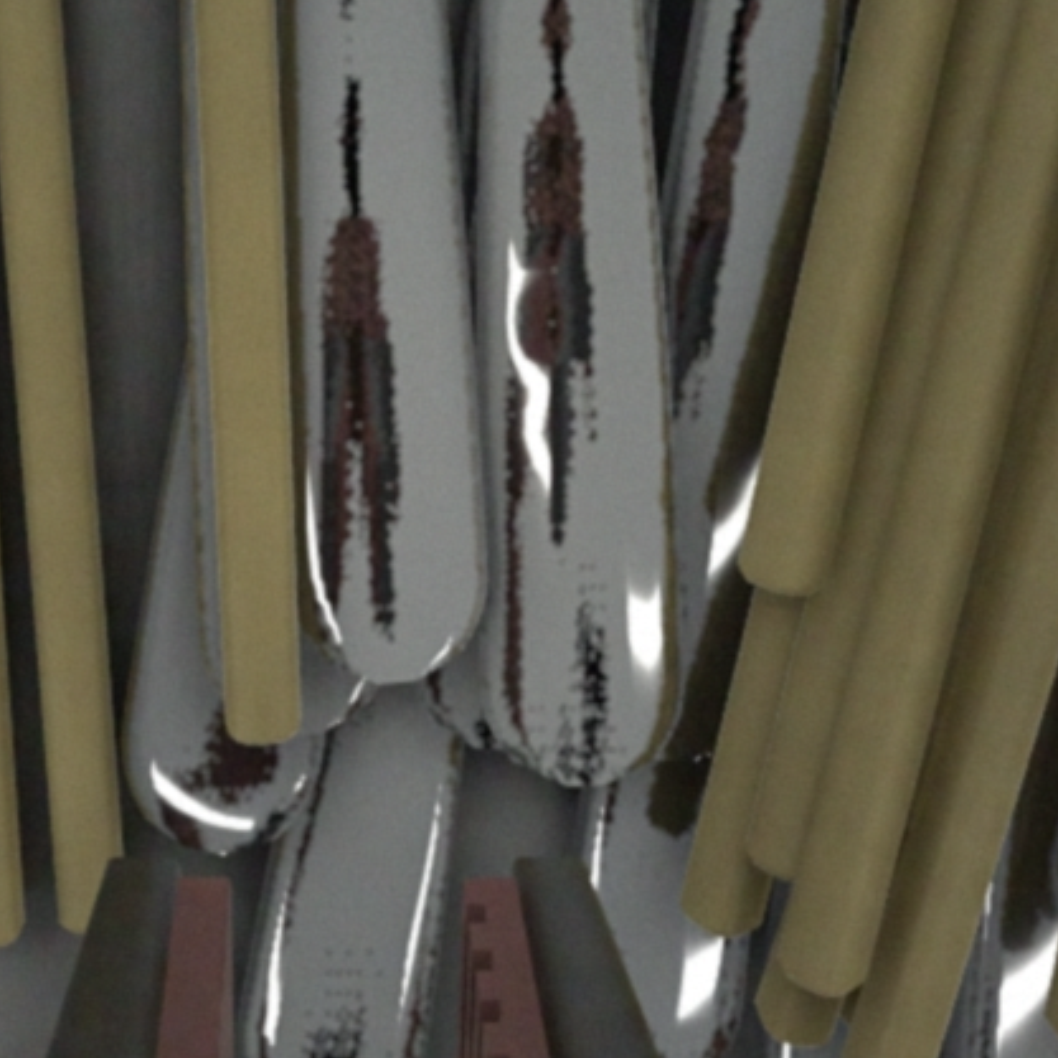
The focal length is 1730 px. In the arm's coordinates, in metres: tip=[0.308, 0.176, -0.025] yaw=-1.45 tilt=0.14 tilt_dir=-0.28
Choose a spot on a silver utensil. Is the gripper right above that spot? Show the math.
Silver utensil: at (346, 97)
Spot straight below the gripper: (304, 730)
Error right in the image ≈ 0.003 m
Error up in the image ≈ 0.052 m
Image right, in the arm's axes = (cos(yaw), sin(yaw)) = (cos(-1.45), sin(-1.45)) = (0.121, -0.993)
Image up, in the arm's axes = (-sin(yaw), cos(yaw)) = (0.993, 0.121)
Move = error right × image right + error up × image up = 0.003 × (0.121, -0.993) + 0.052 × (0.993, 0.121) = (0.052, 0.003) m
Goal = tip + move = (0.308, 0.176) + (0.052, 0.003) = (0.360, 0.179) m
Length of the move = √(0.052² + 0.003²) = 0.052 m
Lined up (within 0.02 m)? 0.052 ≥ 0.02, so no
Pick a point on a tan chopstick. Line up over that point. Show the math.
Tan chopstick: at (239, 399)
Spot straight below the gripper: (304, 730)
Error right in the image ≈ -0.005 m
Error up in the image ≈ 0.030 m
Image right, in the arm's axes = (cos(yaw), sin(yaw)) = (cos(-1.45), sin(-1.45)) = (0.121, -0.993)
Image up, in the arm's axes = (-sin(yaw), cos(yaw)) = (0.993, 0.121)
Move = error right × image right + error up × image up = -0.005 × (0.121, -0.993) + 0.030 × (0.993, 0.121) = (0.029, 0.009) m
Goal = tip + move = (0.308, 0.176) + (0.029, 0.009) = (0.337, 0.185) m
Length of the move = √(0.029² + 0.009²) = 0.030 m
Already lined up (within 0.02 m)? 0.030 ≥ 0.02, so no
